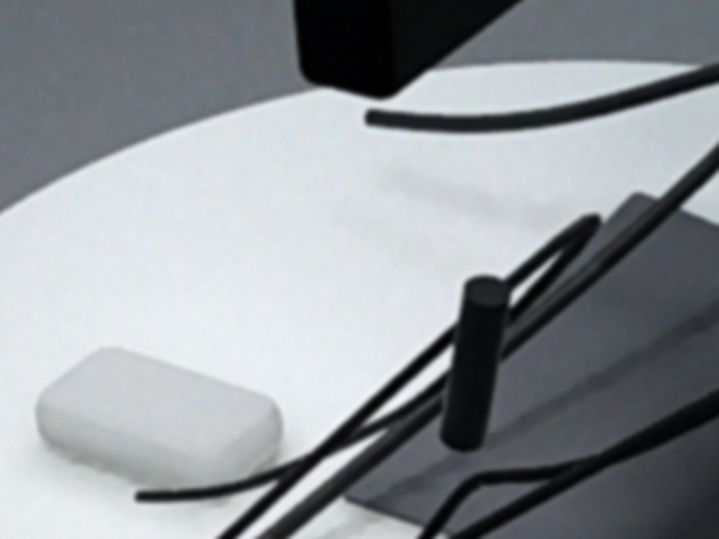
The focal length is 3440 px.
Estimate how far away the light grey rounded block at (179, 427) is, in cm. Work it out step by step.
True span ≈ 10.1 cm
Opposite edges: (48, 384), (268, 457)
Apparent span = √((268 - 48)² + (457 - 384)²) = 232 px
Distance from the camera = focal length × true span / apparent span = 3440 × 10.1 / 232 = 149.8 cm
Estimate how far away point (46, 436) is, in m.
1.437
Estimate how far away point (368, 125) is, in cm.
157.5
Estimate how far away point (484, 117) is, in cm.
152.1
